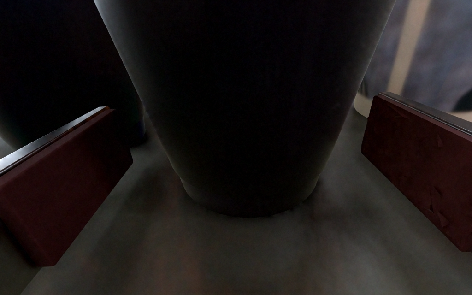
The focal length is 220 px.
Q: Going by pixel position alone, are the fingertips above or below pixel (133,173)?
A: above
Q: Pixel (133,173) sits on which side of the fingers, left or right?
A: left
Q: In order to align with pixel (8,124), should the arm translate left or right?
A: left
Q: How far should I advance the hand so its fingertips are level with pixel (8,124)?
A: 0.5 cm
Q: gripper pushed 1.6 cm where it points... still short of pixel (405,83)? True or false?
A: true
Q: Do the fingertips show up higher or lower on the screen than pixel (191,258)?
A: higher
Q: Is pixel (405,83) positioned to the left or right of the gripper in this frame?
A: right
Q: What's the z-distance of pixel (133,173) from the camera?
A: 9.6 cm
